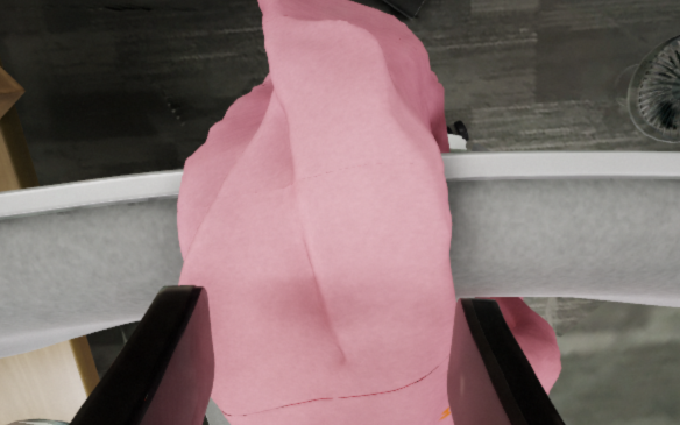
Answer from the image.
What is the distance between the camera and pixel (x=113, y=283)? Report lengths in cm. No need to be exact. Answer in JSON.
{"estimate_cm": 14}
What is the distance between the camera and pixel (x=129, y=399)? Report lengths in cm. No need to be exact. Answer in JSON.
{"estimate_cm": 6}
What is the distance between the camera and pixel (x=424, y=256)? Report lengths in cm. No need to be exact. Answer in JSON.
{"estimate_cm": 10}
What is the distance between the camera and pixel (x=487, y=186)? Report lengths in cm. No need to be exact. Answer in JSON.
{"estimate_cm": 13}
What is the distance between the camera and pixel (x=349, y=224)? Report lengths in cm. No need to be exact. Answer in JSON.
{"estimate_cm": 10}
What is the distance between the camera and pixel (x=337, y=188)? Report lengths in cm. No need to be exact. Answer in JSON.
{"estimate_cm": 10}
